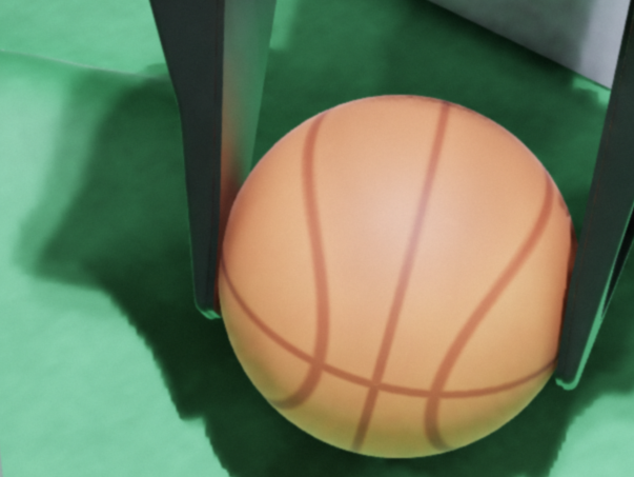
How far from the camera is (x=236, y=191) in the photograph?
0.503 meters

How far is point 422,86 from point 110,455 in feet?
0.347

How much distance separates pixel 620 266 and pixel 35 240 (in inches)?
4.48

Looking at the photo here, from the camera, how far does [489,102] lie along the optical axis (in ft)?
1.919

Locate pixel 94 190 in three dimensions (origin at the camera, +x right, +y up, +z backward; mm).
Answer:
(-41, 9, -561)

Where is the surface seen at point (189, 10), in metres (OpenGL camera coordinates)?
(-0.019, 0.035, -0.470)

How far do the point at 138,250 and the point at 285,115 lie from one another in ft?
0.138

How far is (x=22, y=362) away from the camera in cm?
54.0

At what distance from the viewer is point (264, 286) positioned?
483 mm

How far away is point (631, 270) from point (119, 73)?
4.12 inches

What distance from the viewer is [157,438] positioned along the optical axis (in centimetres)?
52.9

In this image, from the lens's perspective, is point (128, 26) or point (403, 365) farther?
point (128, 26)

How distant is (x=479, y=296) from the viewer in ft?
1.561

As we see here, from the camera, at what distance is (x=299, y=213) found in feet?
1.576

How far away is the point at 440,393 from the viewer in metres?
0.480

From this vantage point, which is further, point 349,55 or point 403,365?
point 349,55

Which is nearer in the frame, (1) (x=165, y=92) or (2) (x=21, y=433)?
(2) (x=21, y=433)
